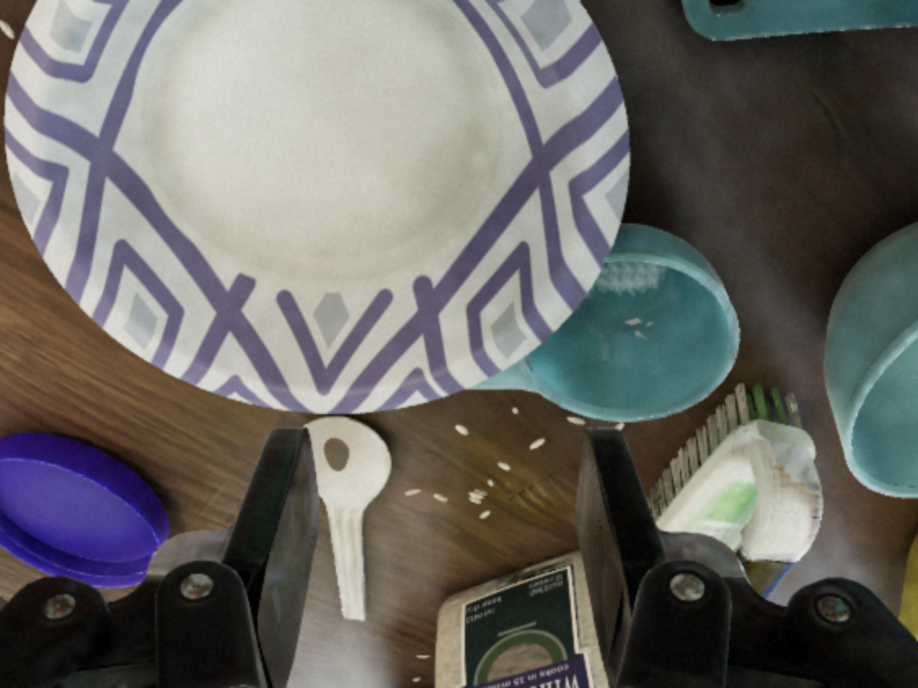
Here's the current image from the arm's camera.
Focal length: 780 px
Prompt: How far is the patterned plate at pixel (207, 124) laterally from where the fingertips are?
Response: 66 mm left.

Prompt: How far is the patterned plate at pixel (207, 124) in front of your fingers, counting only the gripper's forward direction?
Response: Approx. 89 mm.

Prompt: Sideways and up-down adjustment to point the claw at the off-white spoon at pixel (349, 491)?
Response: 41 mm left, then 102 mm down.

Prompt: Give the lateral move that would center the gripper on pixel (832, 385).
Response: 113 mm right.

Prompt: how far away is the off-white spoon at pixel (349, 491) from the camera in this shot
Response: Approx. 306 mm.

Prompt: Could you work out how far sideways the hand has to go to line up with pixel (304, 361)?
Response: 42 mm left.

Prompt: What forward advance puts the fingertips level with pixel (304, 361)?
Response: Approx. 82 mm.

Prompt: Forward gap along the approach axis between gripper tips and pixel (832, 385)?
Response: Approx. 71 mm.

